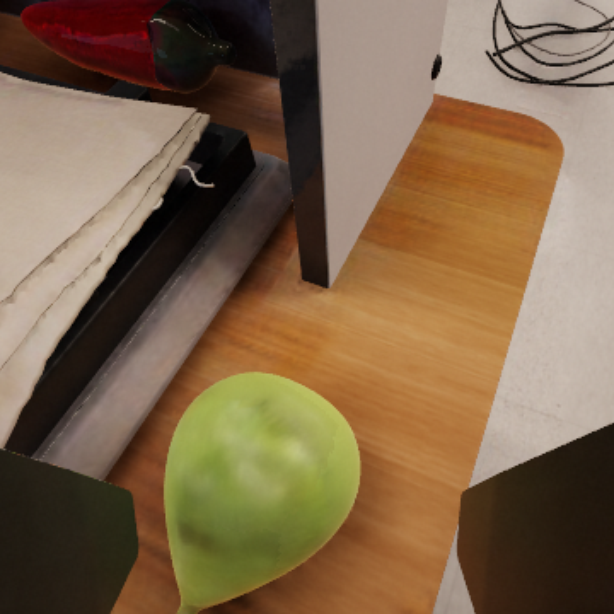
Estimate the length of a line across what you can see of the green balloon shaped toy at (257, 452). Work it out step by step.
Real size ≈ 3.5 cm
Edges: (247, 373), (274, 579)
Size in the image = sqrt((274 - 247)^2 + (579 - 373)^2) = 208 px
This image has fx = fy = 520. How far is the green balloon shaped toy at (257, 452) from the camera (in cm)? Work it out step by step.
Distance from the camera = focal length * real size / size in the image = 520 * 3.5 / 208 = 8.8 cm
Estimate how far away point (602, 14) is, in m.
1.24
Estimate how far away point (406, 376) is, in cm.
12.8
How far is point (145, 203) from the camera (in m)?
0.11
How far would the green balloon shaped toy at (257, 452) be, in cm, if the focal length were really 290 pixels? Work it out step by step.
Distance from the camera = focal length * real size / size in the image = 290 * 3.5 / 208 = 4.9 cm
